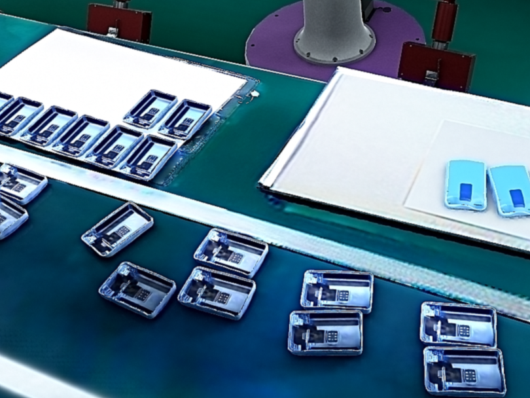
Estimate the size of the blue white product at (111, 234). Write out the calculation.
True span ~ 10.1 cm
Endpoints: (92, 249), (143, 211)
Span in the image = sqrt((143 - 92)**2 + (249 - 211)**2) = 64 px
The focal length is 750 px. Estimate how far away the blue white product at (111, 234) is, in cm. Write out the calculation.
Depth = focal length * true span / span in the image = 750 * 10.1 / 64 = 118.4 cm
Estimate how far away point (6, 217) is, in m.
1.25
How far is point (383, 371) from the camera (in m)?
0.99
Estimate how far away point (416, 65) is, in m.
1.72
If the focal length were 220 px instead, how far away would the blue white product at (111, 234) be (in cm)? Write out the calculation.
Depth = focal length * true span / span in the image = 220 * 10.1 / 64 = 34.7 cm
